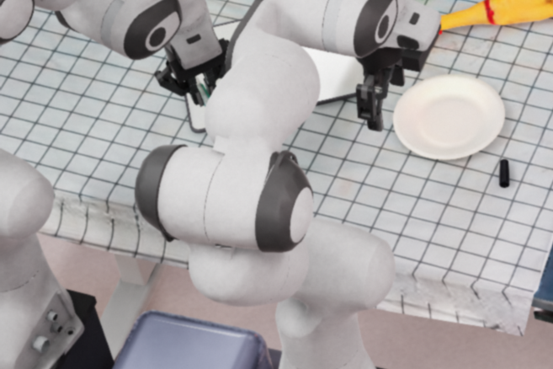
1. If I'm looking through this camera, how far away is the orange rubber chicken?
367 cm
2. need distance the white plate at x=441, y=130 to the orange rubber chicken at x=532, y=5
26 cm
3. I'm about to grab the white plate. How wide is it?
18 cm
